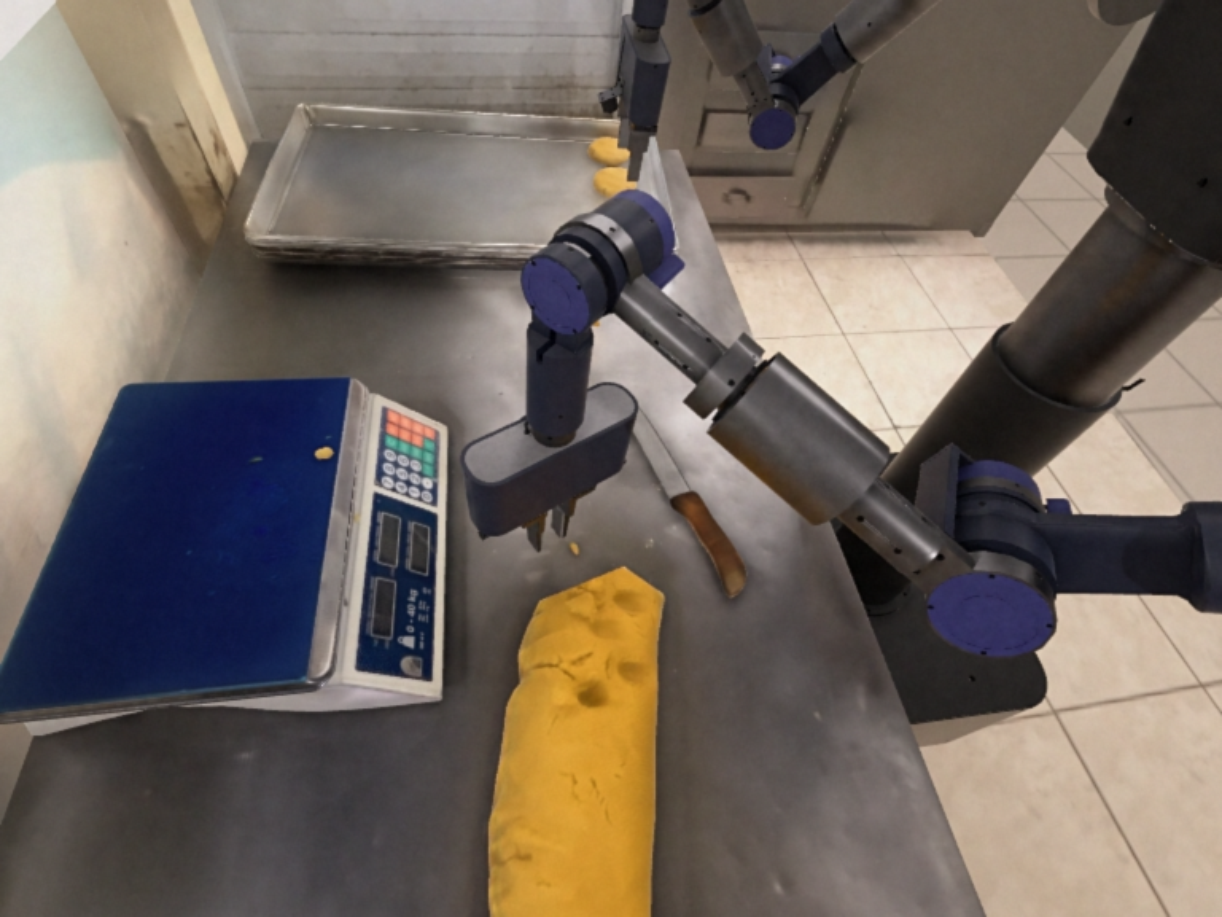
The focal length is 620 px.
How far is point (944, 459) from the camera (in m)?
0.490
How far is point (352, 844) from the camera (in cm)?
51.1
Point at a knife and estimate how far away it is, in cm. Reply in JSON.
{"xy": [726, 556], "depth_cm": 68.4}
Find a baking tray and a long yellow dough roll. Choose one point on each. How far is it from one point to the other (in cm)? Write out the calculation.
Baking tray: at (366, 174), depth ≈ 102.5 cm
Long yellow dough roll: at (591, 747), depth ≈ 51.1 cm
Difference in the image plane ≈ 80.6 cm
Depth difference = 102.5 - 51.1 = 51.4 cm
Distance = sqrt(difference in the image plane^2 + depth difference^2) = sqrt(80.6^2 + 51.4^2) = 95.6 cm
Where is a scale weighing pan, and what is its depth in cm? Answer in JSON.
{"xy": [163, 615], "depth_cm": 49.3}
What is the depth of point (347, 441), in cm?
61.5
